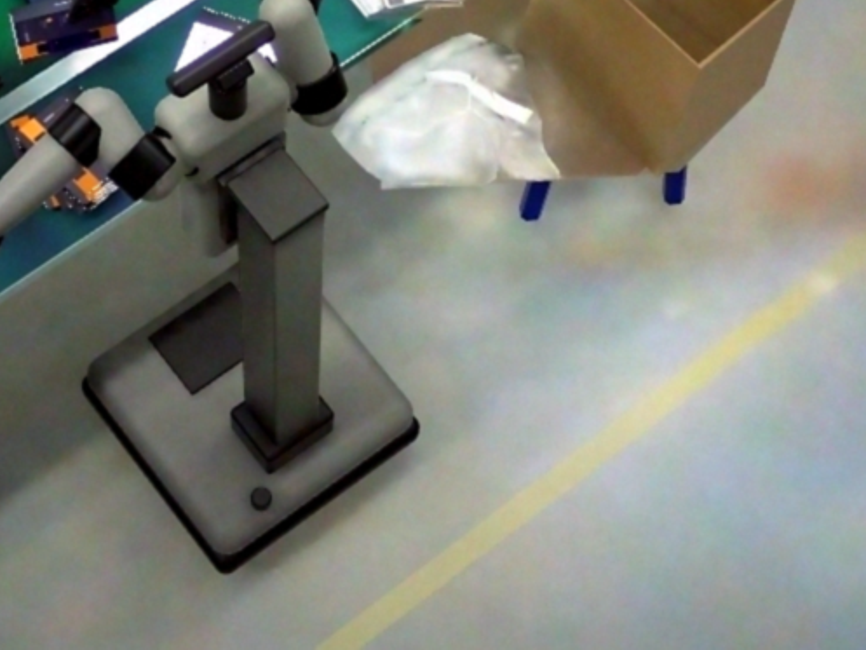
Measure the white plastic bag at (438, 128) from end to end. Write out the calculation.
Physical size ≈ 36.4 cm
Opposite edges: (352, 155), (531, 99)
Size in the image = sqrt((531 - 352)^2 + (155 - 99)^2) = 188 px
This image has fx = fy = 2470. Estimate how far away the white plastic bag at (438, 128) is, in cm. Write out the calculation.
Depth = focal length * physical size / size in the image = 2470 * 36.4 / 188 = 478.2 cm
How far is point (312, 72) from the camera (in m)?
3.783
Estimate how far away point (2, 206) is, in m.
3.700
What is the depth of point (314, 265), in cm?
397.8
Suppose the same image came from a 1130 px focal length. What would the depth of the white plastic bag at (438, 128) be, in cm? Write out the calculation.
Depth = focal length * physical size / size in the image = 1130 * 36.4 / 188 = 218.8 cm
